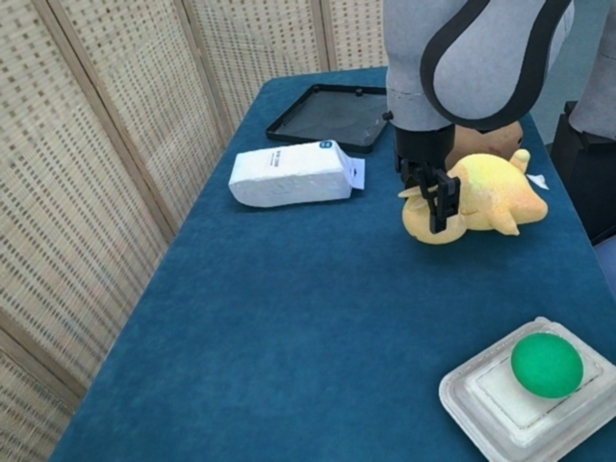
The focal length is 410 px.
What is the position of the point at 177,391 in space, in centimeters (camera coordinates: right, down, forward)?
(-17.4, 21.4, 55.2)

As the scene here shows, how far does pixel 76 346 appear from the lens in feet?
3.159

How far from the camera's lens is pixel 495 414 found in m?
0.407

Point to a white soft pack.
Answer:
[303,174]

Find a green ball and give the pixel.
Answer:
(551, 360)

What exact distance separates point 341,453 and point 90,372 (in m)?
0.793

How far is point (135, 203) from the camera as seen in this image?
1.133 metres

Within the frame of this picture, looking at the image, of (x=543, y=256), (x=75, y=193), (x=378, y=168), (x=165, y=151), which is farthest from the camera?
(x=165, y=151)

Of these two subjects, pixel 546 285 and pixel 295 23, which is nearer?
pixel 546 285

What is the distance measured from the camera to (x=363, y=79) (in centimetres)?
119.2

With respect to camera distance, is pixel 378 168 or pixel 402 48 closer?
pixel 402 48

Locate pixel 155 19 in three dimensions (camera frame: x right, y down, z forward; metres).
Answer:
(-0.434, -0.601, 1.174)

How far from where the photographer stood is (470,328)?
546 mm

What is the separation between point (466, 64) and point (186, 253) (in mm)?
583

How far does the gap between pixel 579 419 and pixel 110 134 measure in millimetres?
1070

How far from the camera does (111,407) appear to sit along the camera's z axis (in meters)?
0.551

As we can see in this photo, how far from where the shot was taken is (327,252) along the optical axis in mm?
696

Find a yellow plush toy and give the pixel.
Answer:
[511, 195]

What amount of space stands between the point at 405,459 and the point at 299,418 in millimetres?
128

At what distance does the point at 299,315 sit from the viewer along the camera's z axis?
61.0 centimetres
